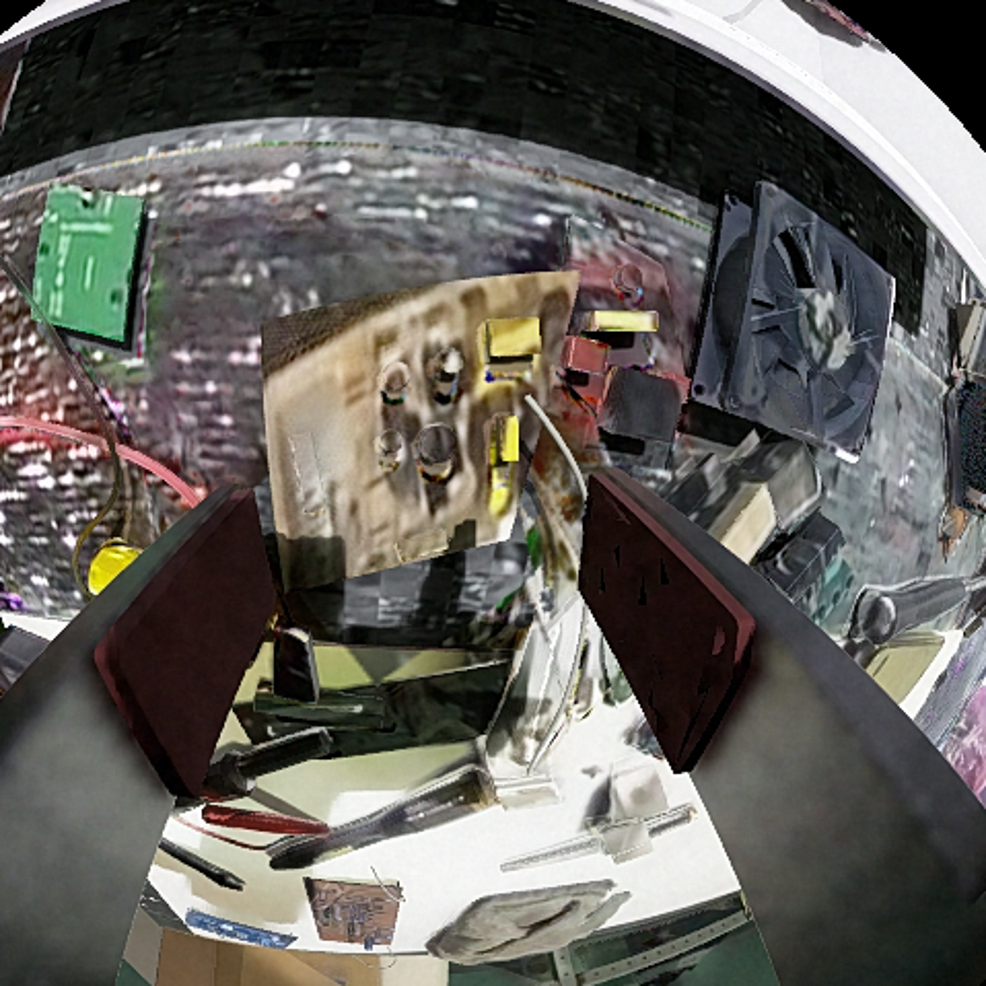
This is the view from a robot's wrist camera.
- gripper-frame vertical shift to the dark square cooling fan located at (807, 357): Up by 4.1 centimeters.
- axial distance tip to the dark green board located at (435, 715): 6.8 centimeters.
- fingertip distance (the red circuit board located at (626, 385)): 9.0 centimeters.
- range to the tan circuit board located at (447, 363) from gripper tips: 6.4 centimeters.
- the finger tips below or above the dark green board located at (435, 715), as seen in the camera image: Above.
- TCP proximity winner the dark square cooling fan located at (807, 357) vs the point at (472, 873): The dark square cooling fan located at (807, 357).
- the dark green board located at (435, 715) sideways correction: Right by 0.5 centimeters.
